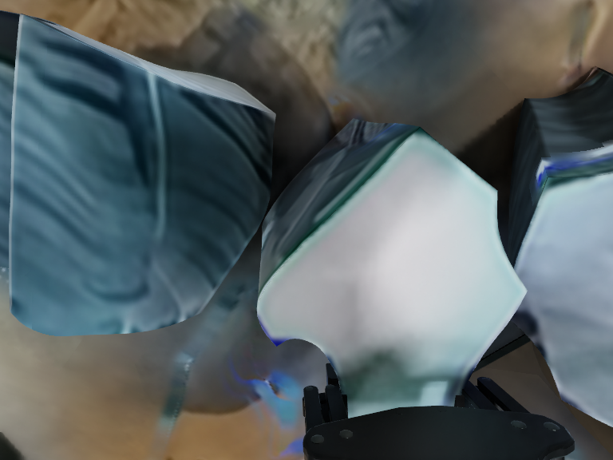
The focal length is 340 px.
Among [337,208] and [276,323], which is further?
[276,323]

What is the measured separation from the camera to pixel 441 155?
0.379 ft

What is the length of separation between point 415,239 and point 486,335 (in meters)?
0.056

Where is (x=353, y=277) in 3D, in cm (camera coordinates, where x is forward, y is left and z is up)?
(13.3, -1.8, -1.9)

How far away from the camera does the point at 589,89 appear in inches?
7.82

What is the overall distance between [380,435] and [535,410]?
169 millimetres

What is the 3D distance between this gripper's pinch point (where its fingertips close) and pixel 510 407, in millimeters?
62

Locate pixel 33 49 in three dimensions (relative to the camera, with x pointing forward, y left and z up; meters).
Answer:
(0.106, 0.086, 0.056)

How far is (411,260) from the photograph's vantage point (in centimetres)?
13.1

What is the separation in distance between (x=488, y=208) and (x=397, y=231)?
1.35 inches

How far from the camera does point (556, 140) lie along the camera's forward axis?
16.2 cm

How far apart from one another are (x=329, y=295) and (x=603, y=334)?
0.126m

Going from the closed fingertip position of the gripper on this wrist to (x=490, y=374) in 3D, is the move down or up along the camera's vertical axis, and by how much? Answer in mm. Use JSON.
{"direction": "down", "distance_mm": 31}

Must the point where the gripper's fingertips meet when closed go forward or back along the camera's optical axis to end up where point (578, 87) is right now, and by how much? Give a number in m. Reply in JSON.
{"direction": "forward", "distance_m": 0.025}

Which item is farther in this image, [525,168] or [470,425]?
[525,168]

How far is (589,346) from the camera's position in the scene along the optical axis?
0.508ft

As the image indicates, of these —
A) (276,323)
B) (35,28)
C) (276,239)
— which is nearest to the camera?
(35,28)

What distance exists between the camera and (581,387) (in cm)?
15.9

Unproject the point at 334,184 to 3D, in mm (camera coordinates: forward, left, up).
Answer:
(142, -12, 19)

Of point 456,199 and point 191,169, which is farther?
point 191,169

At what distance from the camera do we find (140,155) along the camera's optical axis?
133 mm

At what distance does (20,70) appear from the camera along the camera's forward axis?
0.358 feet

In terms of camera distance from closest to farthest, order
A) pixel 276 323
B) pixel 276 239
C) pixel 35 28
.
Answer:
pixel 35 28 < pixel 276 323 < pixel 276 239

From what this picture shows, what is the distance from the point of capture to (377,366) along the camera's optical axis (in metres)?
0.149

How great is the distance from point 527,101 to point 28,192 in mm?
255

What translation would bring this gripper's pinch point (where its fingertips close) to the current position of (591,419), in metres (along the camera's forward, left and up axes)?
(0.006, -0.117, -0.026)

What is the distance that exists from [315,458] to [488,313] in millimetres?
87
